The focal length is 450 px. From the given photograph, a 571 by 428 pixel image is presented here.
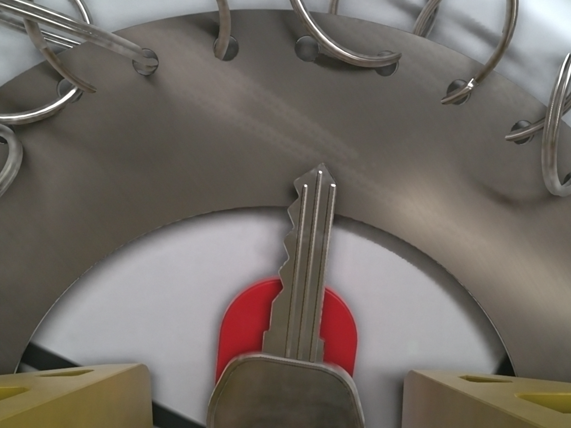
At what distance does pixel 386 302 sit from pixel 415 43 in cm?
4.0

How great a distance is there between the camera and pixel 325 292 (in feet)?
0.225

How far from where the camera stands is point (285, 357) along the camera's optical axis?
6.6 centimetres

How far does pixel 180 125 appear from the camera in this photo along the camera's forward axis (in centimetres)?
6.4

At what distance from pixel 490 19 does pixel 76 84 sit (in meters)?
0.061

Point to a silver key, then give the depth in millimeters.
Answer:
(264, 364), 67 millimeters

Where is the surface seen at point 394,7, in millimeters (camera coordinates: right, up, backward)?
(16, 31, -67)

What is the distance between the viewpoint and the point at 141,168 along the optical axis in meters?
0.064

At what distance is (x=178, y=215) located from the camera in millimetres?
66

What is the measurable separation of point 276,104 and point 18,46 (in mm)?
39

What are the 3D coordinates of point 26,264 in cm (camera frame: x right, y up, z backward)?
(-3.8, -0.7, -6.6)

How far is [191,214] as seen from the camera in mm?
66

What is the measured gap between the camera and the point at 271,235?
7.2cm

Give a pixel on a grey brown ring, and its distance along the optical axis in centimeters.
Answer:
[87, 202], 6.5 centimeters

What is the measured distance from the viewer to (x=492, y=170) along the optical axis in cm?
6.6
